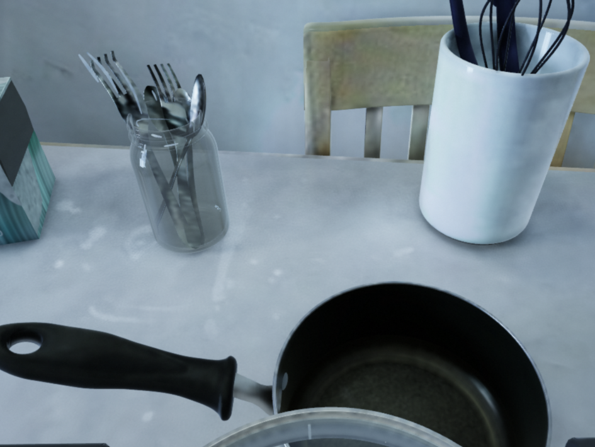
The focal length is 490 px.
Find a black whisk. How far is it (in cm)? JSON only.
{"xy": [514, 7], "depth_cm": 33.8}
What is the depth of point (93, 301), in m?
0.446
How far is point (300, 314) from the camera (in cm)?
43.4
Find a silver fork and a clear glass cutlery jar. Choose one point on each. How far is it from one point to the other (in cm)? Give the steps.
Silver fork: at (134, 106), depth ≈ 42.8 cm
Clear glass cutlery jar: at (182, 176), depth ≈ 42.8 cm
Offset across the image ≈ 7.4 cm
Depth offset = 42.8 - 42.8 = 0.0 cm
Straight-line distance = √(offset across the image² + depth offset²) = √(7.4² + 0.0²) = 7.4 cm
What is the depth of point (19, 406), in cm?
37.0
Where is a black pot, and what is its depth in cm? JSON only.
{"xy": [418, 359], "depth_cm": 39.3}
